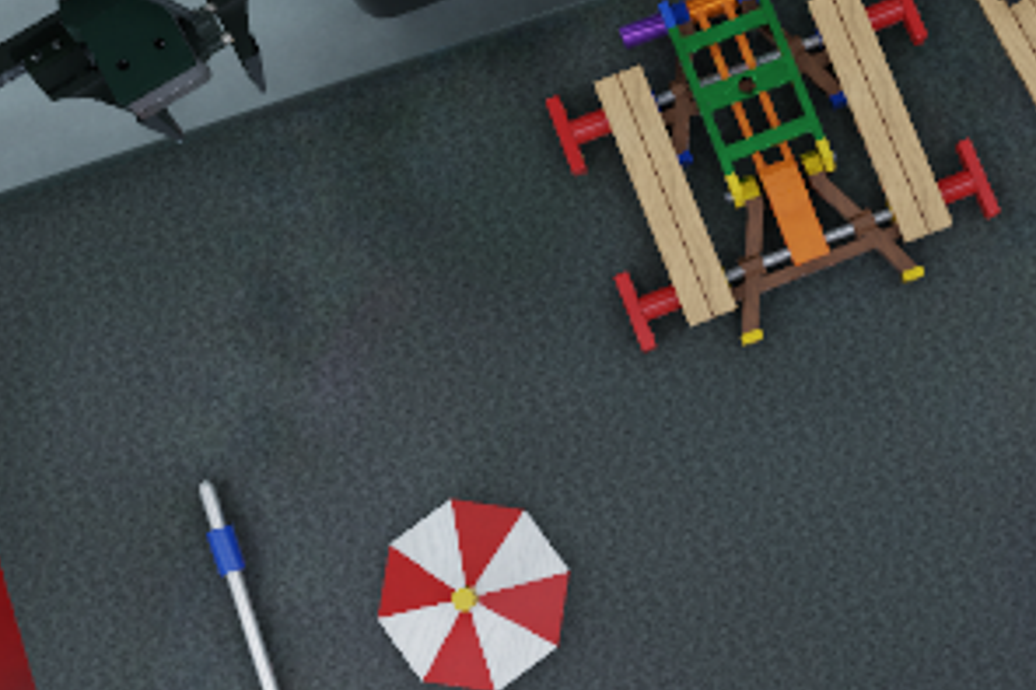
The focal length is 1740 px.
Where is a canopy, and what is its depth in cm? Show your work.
Pixel: (463, 572)
Endpoints: (459, 685), (487, 504)
Size in pixels = √((487 - 459)² + (685 - 504)²) = 183 px
Physical size ≈ 11.1 cm
Depth = focal length × physical size / size in pixels = 1740 × 11.1 / 183 = 105.5 cm
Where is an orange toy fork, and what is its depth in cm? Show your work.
Pixel: (789, 197)
Endpoints: (776, 165), (812, 259)
Size in pixels = √((812 - 776)² + (259 - 165)²) = 101 px
Physical size ≈ 6.2 cm
Depth = focal length × physical size / size in pixels = 1740 × 6.2 / 101 = 106.8 cm
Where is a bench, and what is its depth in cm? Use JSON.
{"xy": [827, 8], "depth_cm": 108.6}
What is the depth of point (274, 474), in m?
1.086
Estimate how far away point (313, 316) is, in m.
1.095
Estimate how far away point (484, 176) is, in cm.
110.3
